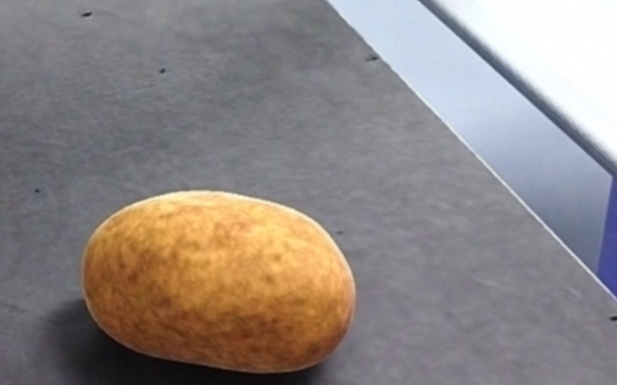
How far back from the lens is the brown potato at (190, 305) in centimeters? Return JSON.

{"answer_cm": 37.4}

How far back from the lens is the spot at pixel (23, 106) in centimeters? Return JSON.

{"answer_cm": 56.2}

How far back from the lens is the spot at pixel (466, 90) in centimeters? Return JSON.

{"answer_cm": 212.5}

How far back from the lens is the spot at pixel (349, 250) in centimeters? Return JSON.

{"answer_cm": 46.5}

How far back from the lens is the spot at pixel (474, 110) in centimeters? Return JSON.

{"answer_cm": 206.7}

